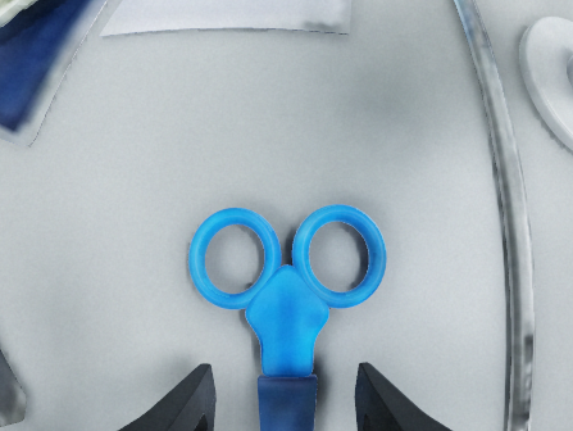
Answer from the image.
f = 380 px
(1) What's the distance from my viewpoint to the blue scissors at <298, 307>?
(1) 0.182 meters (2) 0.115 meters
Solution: 2
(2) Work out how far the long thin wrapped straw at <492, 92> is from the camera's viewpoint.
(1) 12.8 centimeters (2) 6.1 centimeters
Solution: 1
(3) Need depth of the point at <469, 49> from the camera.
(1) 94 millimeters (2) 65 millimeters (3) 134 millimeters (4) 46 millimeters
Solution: 3
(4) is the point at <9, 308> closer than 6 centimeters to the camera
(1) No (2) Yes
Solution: 1
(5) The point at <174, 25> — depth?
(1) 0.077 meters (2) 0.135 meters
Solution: 2
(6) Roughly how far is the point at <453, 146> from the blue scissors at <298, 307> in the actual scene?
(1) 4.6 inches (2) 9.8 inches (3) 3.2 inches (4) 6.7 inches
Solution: 3
